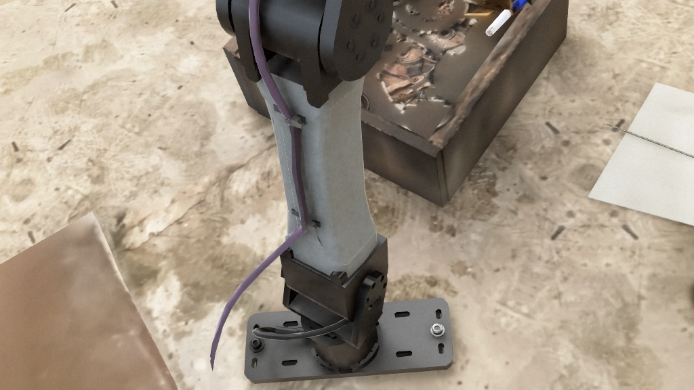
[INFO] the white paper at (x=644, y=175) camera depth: 81 cm.
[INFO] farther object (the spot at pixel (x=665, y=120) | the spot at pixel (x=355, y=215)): The spot at pixel (x=665, y=120).
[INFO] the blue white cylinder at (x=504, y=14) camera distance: 78 cm.
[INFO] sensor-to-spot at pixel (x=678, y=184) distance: 79 cm.
